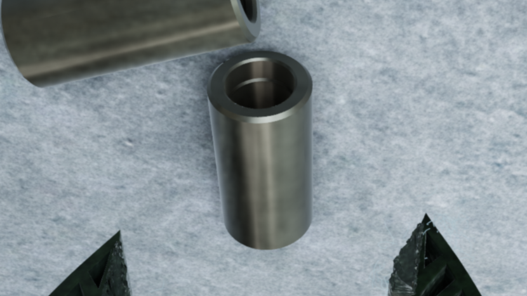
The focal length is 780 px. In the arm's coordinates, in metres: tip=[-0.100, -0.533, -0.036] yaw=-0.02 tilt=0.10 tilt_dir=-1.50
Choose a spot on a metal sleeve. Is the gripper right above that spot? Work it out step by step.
Metal sleeve: at (258, 128)
Spot straight below the gripper: (305, 122)
Error right in the image ≈ -0.008 m
Error up in the image ≈ 0.003 m
Image right, in the arm's axes = (cos(yaw), sin(yaw)) = (cos(-0.02), sin(-0.02)) = (1.000, -0.020)
Image up, in the arm's axes = (-sin(yaw), cos(yaw)) = (0.020, 1.000)
Move = error right × image right + error up × image up = -0.008 × (1.000, -0.020) + 0.003 × (0.020, 1.000) = (-0.008, 0.003) m
Target = tip + move = (-0.100, -0.533) + (-0.008, 0.003) = (-0.108, -0.530) m
Length of the move = √((-0.008)² + 0.003²) = 0.009 m
Lined up (within 0.02 m)? 0.009 < 0.02, so yes
